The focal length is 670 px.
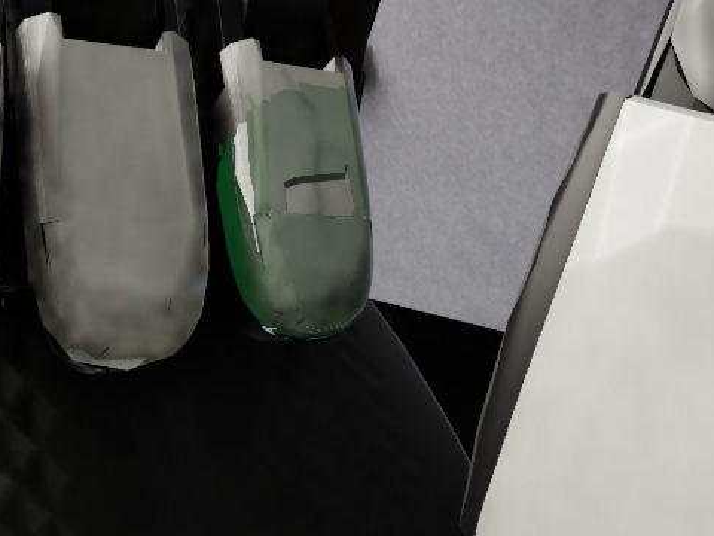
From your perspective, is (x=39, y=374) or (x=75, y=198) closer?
(x=75, y=198)

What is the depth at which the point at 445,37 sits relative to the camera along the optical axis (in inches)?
10.39

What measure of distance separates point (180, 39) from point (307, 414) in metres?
0.05

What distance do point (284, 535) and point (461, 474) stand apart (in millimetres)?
31

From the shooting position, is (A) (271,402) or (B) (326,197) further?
(A) (271,402)

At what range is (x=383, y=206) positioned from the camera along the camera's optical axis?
1.182 feet

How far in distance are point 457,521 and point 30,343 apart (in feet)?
0.20

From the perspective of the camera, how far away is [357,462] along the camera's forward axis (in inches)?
3.49

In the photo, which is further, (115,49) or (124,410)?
(124,410)

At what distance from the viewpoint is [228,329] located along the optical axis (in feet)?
0.33

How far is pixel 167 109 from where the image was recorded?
6.2 centimetres

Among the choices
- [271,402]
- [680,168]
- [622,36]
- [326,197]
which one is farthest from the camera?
[622,36]

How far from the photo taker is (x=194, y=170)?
63mm

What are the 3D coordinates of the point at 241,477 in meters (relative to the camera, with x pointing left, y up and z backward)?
(0.014, -0.026, -0.082)

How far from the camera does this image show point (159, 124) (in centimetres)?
6.2

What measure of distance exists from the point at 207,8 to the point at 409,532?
68mm

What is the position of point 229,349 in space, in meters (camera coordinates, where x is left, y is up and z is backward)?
(0.019, -0.012, -0.097)

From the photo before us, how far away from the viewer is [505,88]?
0.25 m

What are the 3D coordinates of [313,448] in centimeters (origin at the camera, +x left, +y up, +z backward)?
(0.6, -2.4, -8.8)

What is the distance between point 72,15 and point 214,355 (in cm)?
4.9

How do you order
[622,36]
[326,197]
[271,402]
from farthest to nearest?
[622,36], [271,402], [326,197]

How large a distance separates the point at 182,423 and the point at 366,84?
259mm

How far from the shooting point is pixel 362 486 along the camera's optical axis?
0.09 metres
